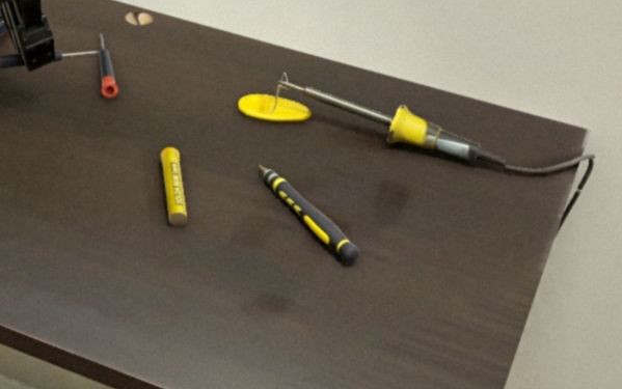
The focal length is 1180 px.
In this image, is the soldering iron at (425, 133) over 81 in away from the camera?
No.
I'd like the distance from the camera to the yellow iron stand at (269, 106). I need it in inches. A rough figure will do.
43 in.
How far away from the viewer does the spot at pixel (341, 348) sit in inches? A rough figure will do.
34 in.
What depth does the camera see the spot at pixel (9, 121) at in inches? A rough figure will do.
41 in.
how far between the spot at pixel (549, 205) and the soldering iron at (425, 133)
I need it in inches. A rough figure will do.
5 in.
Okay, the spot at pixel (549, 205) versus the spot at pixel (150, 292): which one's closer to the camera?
The spot at pixel (150, 292).
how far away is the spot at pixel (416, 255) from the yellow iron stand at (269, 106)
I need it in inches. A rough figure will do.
9 in.
